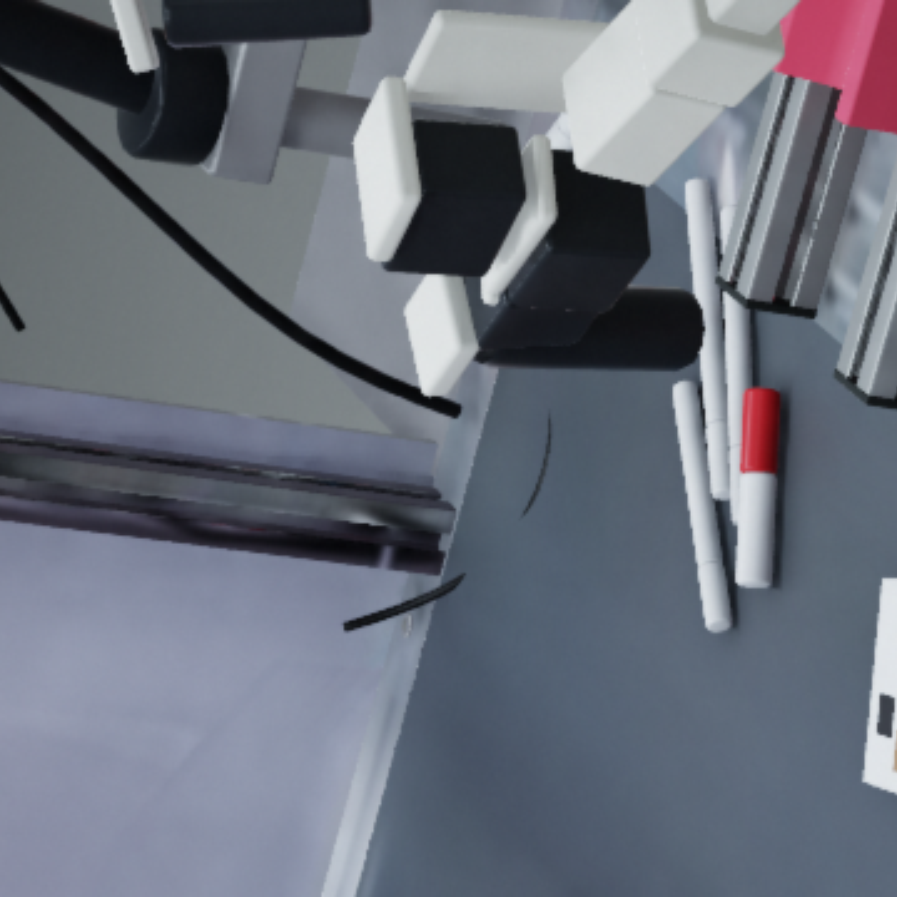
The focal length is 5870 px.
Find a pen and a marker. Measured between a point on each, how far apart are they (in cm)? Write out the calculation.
Pen: at (716, 576), depth ≈ 219.5 cm
Marker: at (763, 512), depth ≈ 216.4 cm
Offset in the image plane ≈ 3.0 cm
Depth offset = 219.5 - 216.4 = 3.1 cm
Total distance = sqrt(offset in the image plane^2 + depth offset^2) = sqrt(3.0^2 + 3.1^2) = 4.3 cm
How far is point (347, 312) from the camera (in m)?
2.581
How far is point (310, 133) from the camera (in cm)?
240.8
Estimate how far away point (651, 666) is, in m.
2.250
